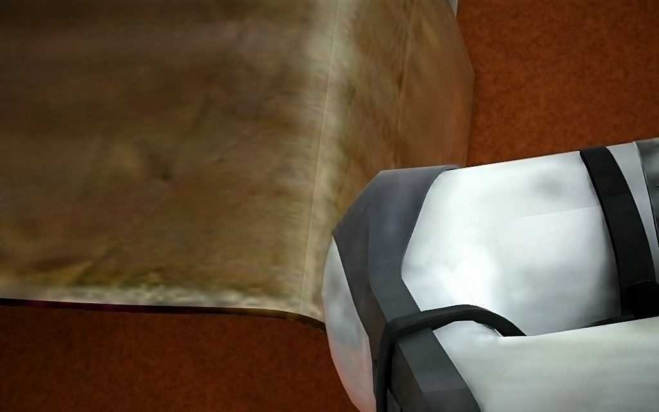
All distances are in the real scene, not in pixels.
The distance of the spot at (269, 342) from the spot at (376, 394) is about 96 centimeters.
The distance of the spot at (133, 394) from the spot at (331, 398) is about 16 centimeters.
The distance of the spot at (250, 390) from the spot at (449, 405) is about 103 centimeters.
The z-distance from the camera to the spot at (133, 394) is 147 centimeters.
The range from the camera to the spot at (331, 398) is 145 centimeters.
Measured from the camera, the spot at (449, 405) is 44 centimeters away.
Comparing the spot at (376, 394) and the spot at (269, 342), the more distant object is the spot at (269, 342).
